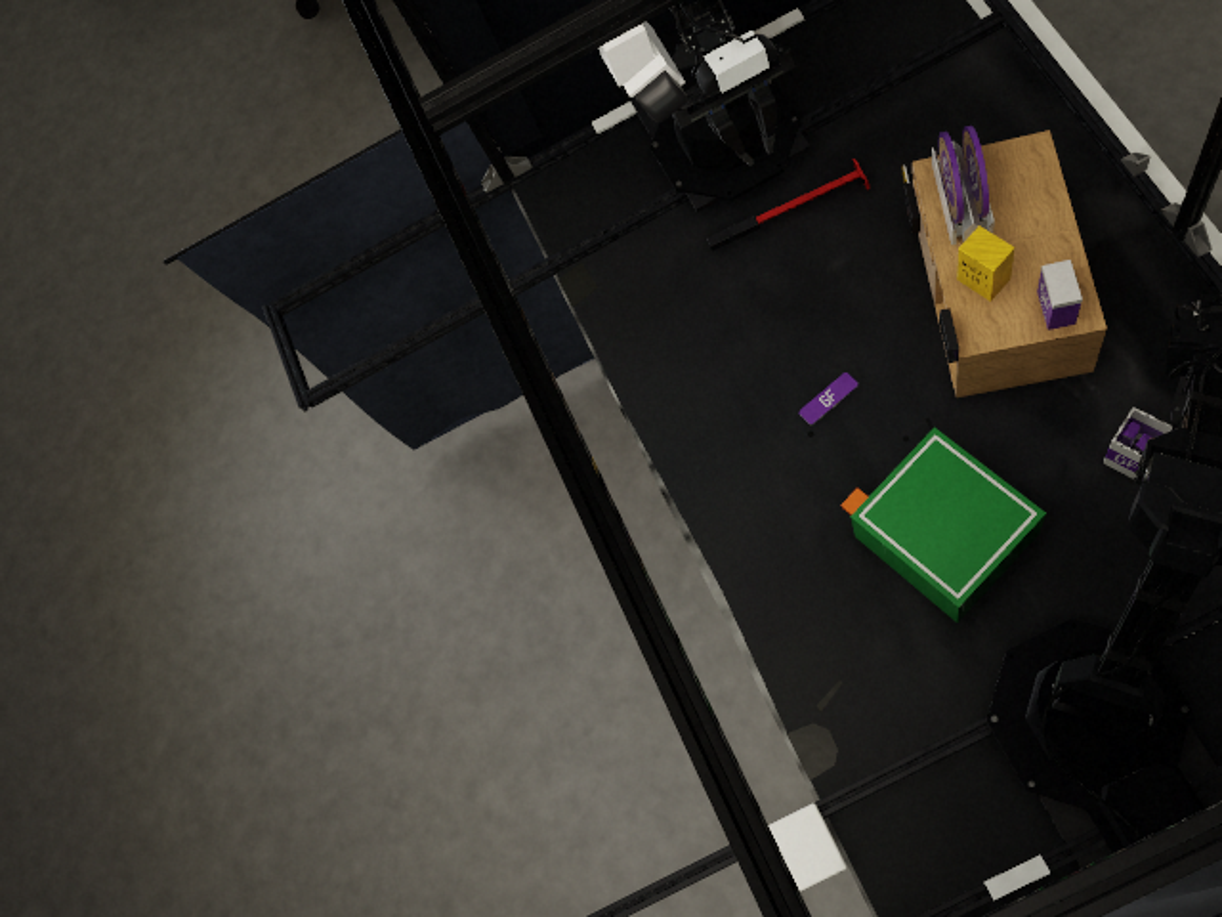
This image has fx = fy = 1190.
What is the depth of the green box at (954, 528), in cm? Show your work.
Physical span ≈ 17.4 cm
Opposite edges: (890, 474), (1005, 571)
Span in the image = √((1005 - 890)² + (571 - 474)²) = 150 px
Distance = focal length · physical span / span in the image = 1190 · 17.4 / 150 = 138.0 cm
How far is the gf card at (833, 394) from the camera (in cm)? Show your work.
Physical span ≈ 8.4 cm
Opposite edges: (804, 419), (852, 378)
Span in the image = √((852 - 804)² + (419 - 378)²) = 63 px
Distance = focal length · physical span / span in the image = 1190 · 8.4 / 63 = 158.7 cm
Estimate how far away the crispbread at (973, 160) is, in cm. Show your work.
Physical span ≈ 10.7 cm
Opposite edges: (965, 126), (987, 213)
Span in the image = √((987 - 965)² + (213 - 126)²) = 90 px
Distance = focal length · physical span / span in the image = 1190 · 10.7 / 90 = 141.5 cm
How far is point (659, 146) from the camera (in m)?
1.744
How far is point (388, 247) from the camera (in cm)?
181.3
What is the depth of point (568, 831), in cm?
220.6
